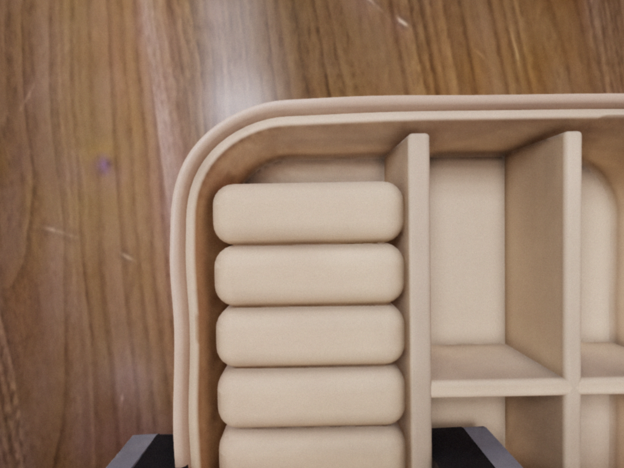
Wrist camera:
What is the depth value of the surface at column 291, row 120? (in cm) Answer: The depth is 6.9 cm.
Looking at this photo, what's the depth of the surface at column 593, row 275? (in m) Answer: Somewhere near 0.092 m.
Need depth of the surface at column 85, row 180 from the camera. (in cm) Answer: Depth: 17.4 cm.
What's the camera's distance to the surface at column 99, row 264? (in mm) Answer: 173 mm from the camera.
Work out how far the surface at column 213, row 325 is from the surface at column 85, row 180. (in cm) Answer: Best guess: 13.3 cm.
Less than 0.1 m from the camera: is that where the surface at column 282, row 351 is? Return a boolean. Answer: true
